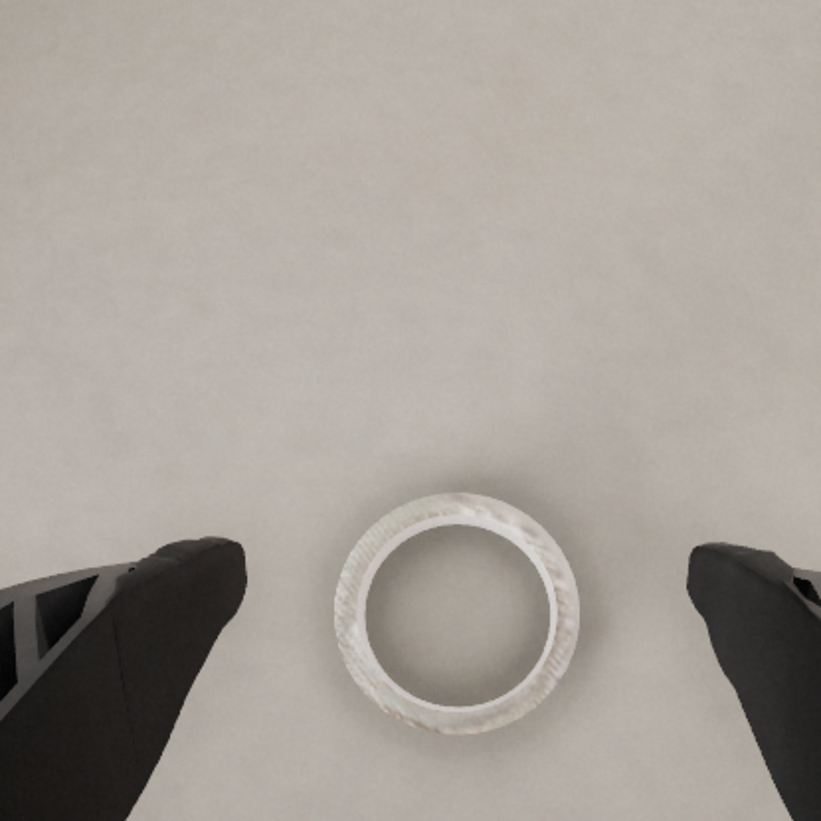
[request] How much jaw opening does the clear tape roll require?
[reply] ~45 mm
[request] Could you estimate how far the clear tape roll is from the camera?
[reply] ~144 mm
